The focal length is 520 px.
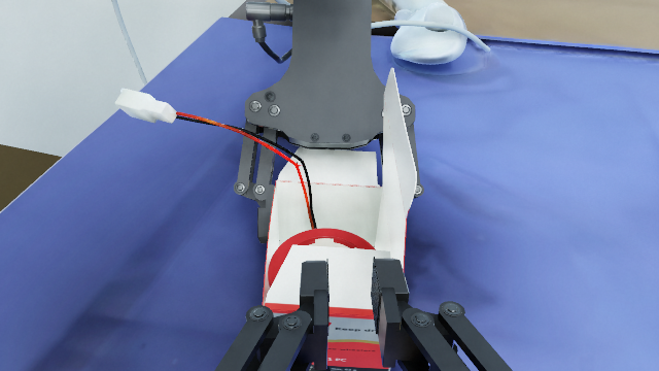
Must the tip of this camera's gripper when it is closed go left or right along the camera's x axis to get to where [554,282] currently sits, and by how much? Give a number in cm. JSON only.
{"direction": "right", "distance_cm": 11.6}

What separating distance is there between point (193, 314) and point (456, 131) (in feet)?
0.761

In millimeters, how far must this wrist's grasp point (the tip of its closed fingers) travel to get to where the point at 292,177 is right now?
103

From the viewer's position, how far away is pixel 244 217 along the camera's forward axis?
1.017ft

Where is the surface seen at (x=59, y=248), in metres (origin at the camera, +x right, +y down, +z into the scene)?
(-0.151, 0.035, 0.287)

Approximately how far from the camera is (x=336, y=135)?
0.887 ft

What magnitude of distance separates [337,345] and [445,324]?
0.085 meters

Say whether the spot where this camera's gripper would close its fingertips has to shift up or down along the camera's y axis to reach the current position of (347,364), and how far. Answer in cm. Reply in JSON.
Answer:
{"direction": "down", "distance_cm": 5.0}

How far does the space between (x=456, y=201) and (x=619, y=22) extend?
0.337m

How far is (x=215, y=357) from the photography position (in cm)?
24.0

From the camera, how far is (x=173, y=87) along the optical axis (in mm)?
422

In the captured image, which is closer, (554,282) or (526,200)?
(554,282)

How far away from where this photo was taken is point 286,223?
0.286m

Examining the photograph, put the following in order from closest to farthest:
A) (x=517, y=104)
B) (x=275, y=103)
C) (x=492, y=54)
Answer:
1. (x=275, y=103)
2. (x=517, y=104)
3. (x=492, y=54)

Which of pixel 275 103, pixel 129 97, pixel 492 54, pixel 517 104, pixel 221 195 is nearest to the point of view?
pixel 129 97

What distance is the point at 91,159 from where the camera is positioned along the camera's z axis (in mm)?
349

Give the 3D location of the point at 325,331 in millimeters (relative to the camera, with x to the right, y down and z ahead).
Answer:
(-1, 40, 143)

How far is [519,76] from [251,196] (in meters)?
0.291

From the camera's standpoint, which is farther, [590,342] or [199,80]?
[199,80]

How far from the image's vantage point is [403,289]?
15.3cm

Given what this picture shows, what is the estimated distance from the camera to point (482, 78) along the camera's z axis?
1.457 feet

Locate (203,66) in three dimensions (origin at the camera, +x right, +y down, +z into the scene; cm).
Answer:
(-11.0, -10.3, 44.9)

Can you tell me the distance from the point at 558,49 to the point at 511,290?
0.312 m

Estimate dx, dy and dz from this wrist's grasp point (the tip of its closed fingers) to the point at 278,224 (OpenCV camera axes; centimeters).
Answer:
(-3.5, -0.7, 11.2)

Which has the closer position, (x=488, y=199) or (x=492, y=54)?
(x=488, y=199)

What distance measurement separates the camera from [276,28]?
510 millimetres

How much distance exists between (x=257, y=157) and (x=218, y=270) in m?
0.101
